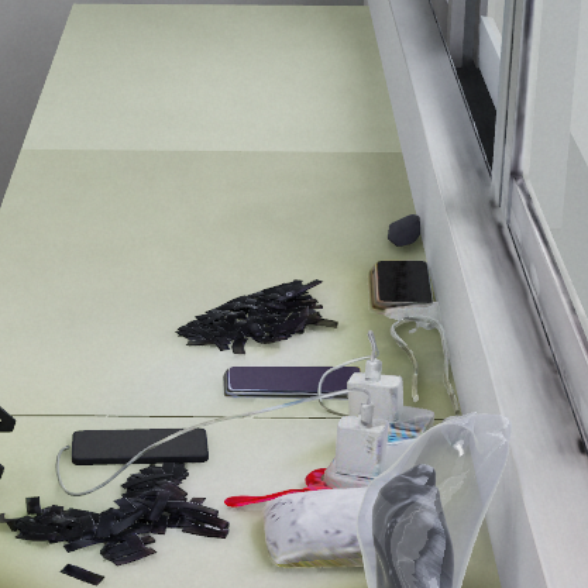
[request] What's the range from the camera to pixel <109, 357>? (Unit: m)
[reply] 2.34 m
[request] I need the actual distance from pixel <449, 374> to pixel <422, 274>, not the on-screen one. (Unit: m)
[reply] 0.30 m
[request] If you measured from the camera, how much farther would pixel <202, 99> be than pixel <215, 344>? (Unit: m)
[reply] 0.99 m
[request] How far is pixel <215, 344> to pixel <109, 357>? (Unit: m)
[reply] 0.14 m
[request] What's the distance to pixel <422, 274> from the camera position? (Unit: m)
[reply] 2.58 m
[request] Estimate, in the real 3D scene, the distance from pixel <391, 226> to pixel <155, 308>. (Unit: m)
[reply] 0.44 m
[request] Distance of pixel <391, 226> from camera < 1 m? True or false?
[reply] false
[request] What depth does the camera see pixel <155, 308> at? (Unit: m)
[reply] 2.48 m
